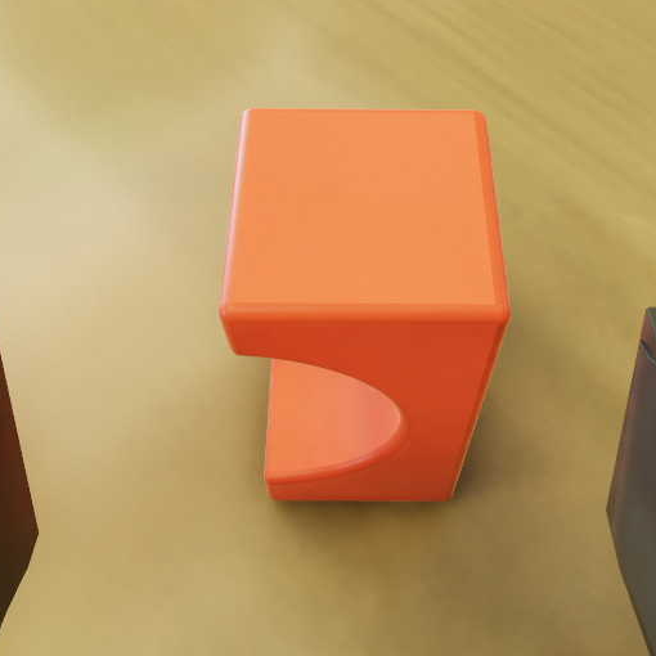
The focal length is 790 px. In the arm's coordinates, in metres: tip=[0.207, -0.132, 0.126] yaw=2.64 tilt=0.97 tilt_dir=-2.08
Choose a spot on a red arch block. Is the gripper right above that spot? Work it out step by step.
Red arch block: at (404, 248)
Spot straight below the gripper: (333, 577)
Offset right in the image: about 0.009 m
Offset up in the image: about 0.020 m
Image right, in the arm's axes = (cos(yaw), sin(yaw)) = (cos(2.64), sin(2.64)) = (-0.877, 0.481)
Image up, in the arm's axes = (-sin(yaw), cos(yaw)) = (-0.481, -0.877)
Move = offset right * image right + offset up * image up = 0.009 * (-0.877, 0.481) + 0.020 * (-0.481, -0.877) = (-0.018, -0.013) m
Goal = tip + move = (0.207, -0.132) + (-0.018, -0.013) = (0.189, -0.145) m
Length of the move = sqrt((-0.018)^2 + (-0.013)^2) = 0.022 m
Lined up (within 0.02 m)? 0.022 >= 0.02, so no
